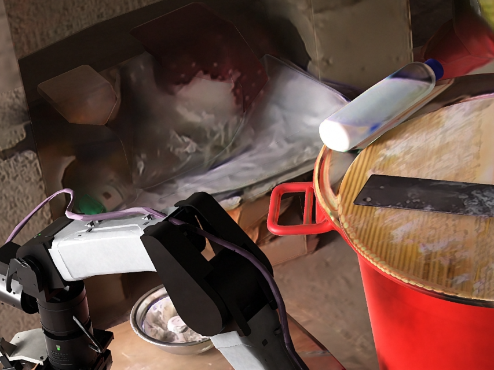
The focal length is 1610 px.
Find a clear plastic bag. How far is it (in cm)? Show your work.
Location: (179, 114)
Endpoints: (152, 55), (199, 164)
Apparent size = √((199 - 152)² + (164 - 55)²) = 119 px
Actual size ≈ 19.8 cm
Distance from the camera = focal length · actual size / apparent size = 1610 · 19.8 / 119 = 267.9 cm
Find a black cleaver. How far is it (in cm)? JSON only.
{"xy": [381, 188], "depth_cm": 197.0}
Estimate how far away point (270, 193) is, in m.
2.684
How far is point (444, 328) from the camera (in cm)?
193.4
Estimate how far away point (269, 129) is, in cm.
271.1
